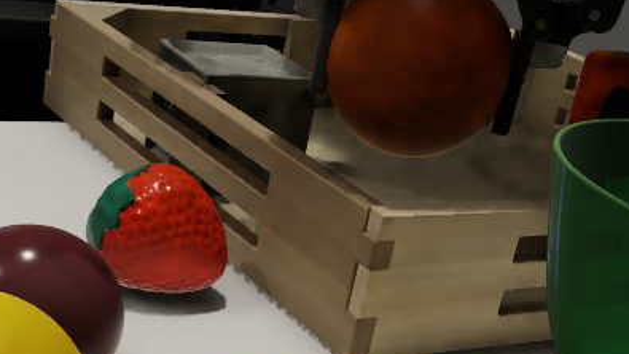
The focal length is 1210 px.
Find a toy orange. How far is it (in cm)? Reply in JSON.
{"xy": [394, 90], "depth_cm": 44.0}
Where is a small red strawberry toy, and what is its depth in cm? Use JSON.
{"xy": [158, 230], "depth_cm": 40.9}
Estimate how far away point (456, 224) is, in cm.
40.3
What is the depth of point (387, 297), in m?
0.403
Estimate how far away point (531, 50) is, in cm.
45.0
